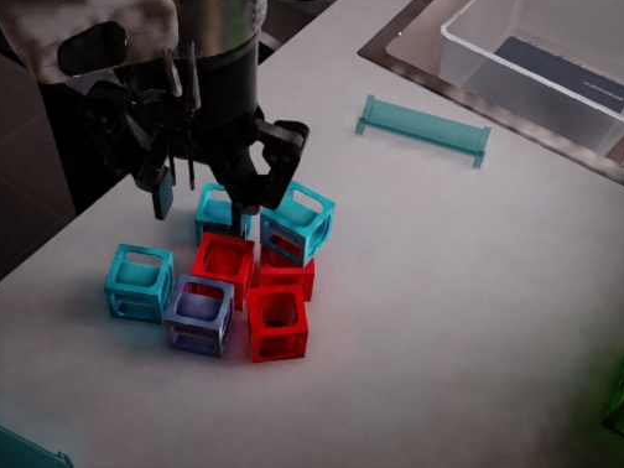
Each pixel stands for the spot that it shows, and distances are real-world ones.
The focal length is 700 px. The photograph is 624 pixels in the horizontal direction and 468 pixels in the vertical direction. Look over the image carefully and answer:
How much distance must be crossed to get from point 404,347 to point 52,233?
4.071ft

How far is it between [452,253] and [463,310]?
0.063m

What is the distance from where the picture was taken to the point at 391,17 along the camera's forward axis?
885mm

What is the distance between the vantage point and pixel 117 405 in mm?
547

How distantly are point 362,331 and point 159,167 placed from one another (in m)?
0.249

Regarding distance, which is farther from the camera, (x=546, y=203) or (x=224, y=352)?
(x=546, y=203)

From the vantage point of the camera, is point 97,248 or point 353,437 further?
point 97,248

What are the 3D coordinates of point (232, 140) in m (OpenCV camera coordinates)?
(-0.048, -0.056, 0.416)

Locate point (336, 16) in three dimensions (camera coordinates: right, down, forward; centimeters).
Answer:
(3.0, -27.2, 87.7)

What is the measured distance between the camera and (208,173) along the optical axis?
701mm

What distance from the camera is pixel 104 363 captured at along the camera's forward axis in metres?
0.568

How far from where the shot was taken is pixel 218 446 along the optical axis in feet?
1.751

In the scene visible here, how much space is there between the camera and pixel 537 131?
0.775 m

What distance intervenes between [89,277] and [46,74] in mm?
336

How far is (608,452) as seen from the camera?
0.556 metres

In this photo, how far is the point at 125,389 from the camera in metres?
0.556

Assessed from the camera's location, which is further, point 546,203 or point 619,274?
point 546,203
